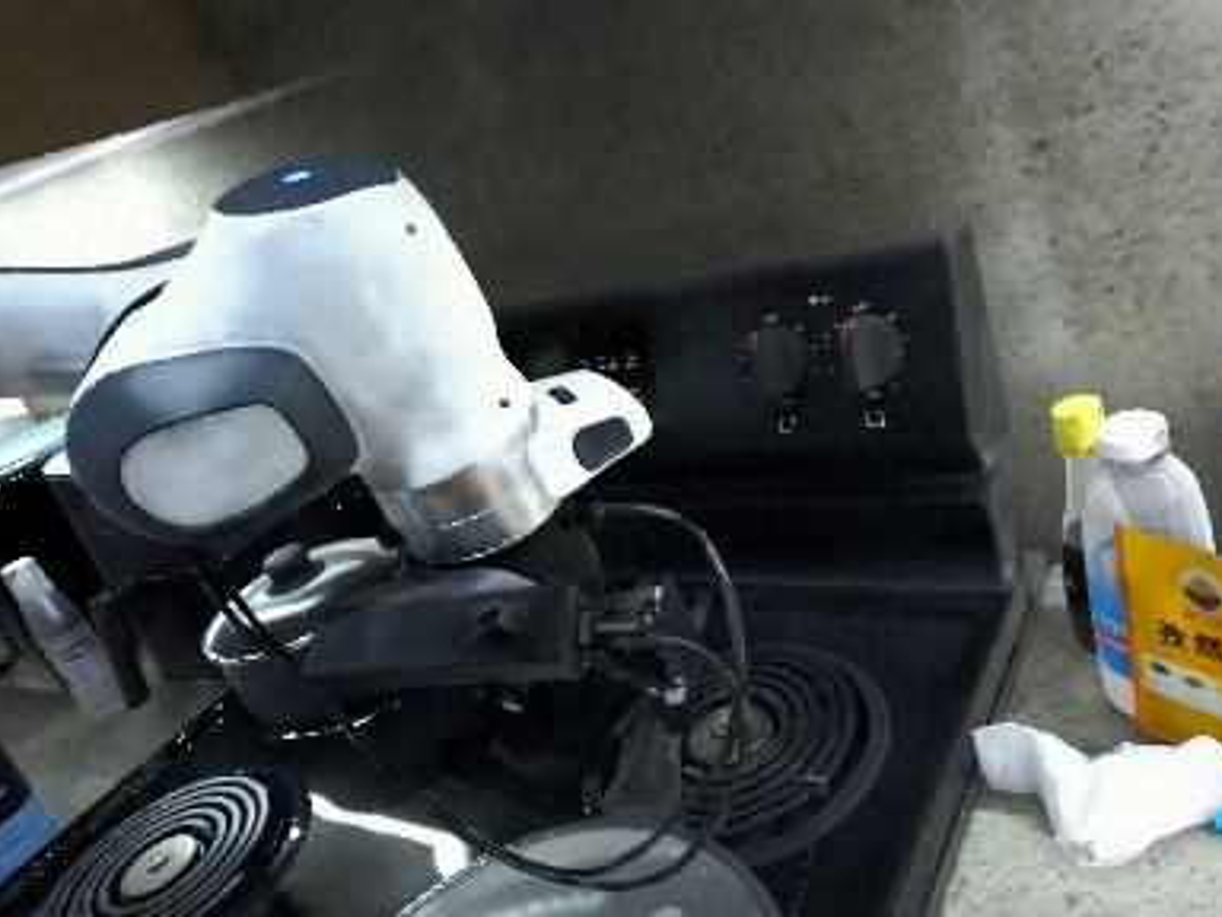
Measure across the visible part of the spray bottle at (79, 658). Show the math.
Physical size ≈ 16.7 cm
Edge pixels: (38, 596), (117, 715)
Apparent size = √((117 - 38)² + (715 - 596)²) = 143 px
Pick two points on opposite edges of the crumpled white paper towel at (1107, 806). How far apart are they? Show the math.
Physical size ≈ 6.9 cm
Edge pixels: (1104, 865), (1111, 748)
Apparent size = √((1111 - 1104)² + (865 - 748)²) = 117 px
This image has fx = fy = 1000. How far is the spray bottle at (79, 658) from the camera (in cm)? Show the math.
Distance from the camera = focal length × physical size / apparent size = 1000 × 16.7 / 143 = 116.8 cm
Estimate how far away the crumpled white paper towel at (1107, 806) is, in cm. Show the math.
Distance from the camera = focal length × physical size / apparent size = 1000 × 6.9 / 117 = 59.0 cm
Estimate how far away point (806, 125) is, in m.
0.800
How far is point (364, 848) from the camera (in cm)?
76.2
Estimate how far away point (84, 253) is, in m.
1.360
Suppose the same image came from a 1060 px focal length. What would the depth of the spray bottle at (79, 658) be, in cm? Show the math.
Distance from the camera = focal length × physical size / apparent size = 1060 × 16.7 / 143 = 123.8 cm
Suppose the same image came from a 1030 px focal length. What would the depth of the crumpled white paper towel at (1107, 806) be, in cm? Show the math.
Distance from the camera = focal length × physical size / apparent size = 1030 × 6.9 / 117 = 60.7 cm
